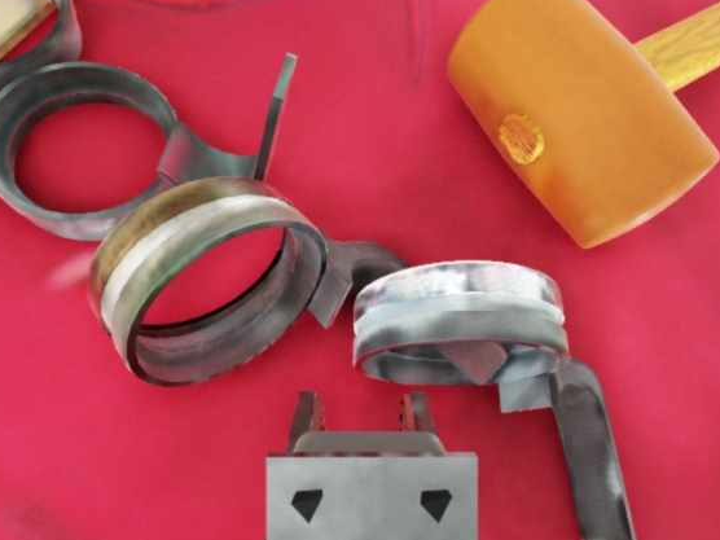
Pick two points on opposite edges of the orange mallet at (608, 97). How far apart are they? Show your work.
Physical size ~ 8.7 cm
Edge pixels: (608, 20), (608, 240)
Apparent size = 240 - 20 = 220 px
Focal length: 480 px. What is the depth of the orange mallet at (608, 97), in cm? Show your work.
Depth = focal length * physical size / apparent size = 480 * 8.7 / 220 = 19.0 cm
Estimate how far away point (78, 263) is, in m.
0.185
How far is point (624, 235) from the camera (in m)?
0.240
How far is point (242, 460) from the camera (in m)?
0.175
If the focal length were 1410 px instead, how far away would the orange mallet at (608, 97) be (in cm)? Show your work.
Depth = focal length * physical size / apparent size = 1410 * 8.7 / 220 = 55.8 cm
